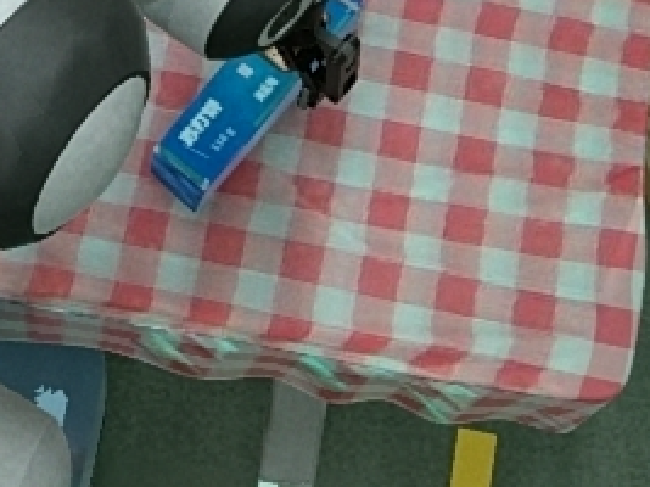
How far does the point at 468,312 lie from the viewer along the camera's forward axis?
1.284 metres

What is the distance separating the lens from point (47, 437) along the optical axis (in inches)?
32.82

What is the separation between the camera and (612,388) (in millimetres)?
1277

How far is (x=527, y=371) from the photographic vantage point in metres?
1.273

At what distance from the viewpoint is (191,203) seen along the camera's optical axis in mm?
1272

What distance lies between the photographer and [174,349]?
1307 mm

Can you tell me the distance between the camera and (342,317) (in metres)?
1.269

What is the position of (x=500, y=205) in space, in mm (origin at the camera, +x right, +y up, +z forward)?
(140, 30, 1318)

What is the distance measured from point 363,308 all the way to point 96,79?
73.2 cm

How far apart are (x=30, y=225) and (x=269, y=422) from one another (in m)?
1.408

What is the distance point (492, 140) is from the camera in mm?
1337

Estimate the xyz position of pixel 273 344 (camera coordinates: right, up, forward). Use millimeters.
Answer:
(-39, -77, 1256)

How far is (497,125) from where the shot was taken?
1342mm

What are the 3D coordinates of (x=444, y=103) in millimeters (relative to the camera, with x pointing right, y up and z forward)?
(97, 113, 1343)
